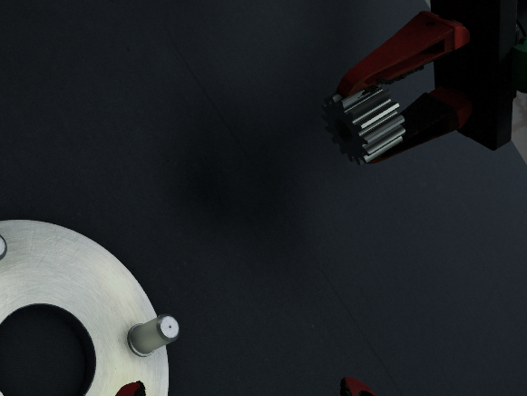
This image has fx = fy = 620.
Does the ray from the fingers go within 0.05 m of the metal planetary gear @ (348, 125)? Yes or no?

no

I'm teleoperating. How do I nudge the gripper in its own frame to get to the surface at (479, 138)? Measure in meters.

0.147 m to the right, 0.064 m up, 0.194 m forward

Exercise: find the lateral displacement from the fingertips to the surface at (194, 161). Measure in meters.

0.031 m to the left

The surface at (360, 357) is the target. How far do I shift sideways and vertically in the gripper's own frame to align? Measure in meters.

0.089 m to the right, 0.098 m down

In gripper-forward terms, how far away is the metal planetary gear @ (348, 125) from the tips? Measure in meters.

0.143 m

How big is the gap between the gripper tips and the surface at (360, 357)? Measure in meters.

0.268 m

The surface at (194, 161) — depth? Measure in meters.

0.417 m

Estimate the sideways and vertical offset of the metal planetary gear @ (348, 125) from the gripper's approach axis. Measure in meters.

0.057 m to the right, 0.075 m up

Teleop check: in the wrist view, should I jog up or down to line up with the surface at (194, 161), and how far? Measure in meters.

0.046 m up

